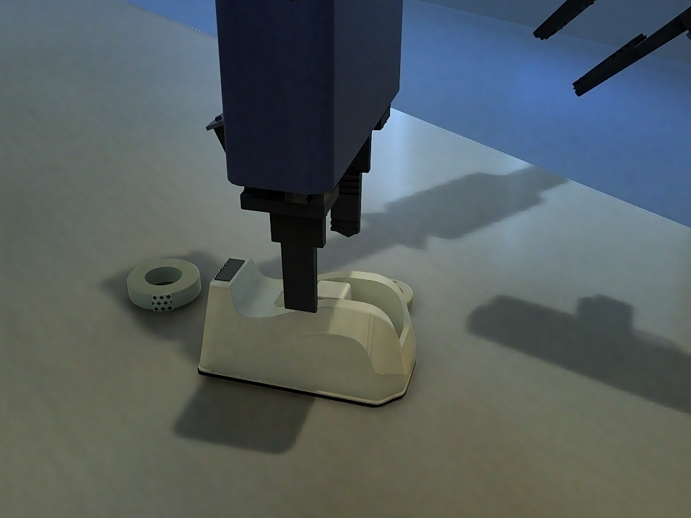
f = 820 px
I'm wondering how far the tape roll at <183, 290> is from the white tape dispenser at <252, 335>. Answer in cm. Round it.
=> They're about 10 cm apart.
Can you measure the point at <134, 45> to the point at <137, 25> in cm? Round it.
=> I'd say 11 cm.
Quick one: depth of the point at <84, 471> in cm? Round it.
=> That's 40 cm.
Which has the larger depth value, the tape roll at <183, 290> or the white tape dispenser at <252, 335>?
=> The tape roll, it's more distant.
Find out if the point at <17, 463> is farther than 70 cm from the camera
=> no
Say whether the point at <137, 25> is located less than 86 cm from the camera that shot this.
=> no
The point at <393, 512> and the point at <536, 338>: which is further from the camera?
=> The point at <536, 338>, by depth.
Judge whether the point at <680, 353> lies more than 100 cm away from the camera.
=> no
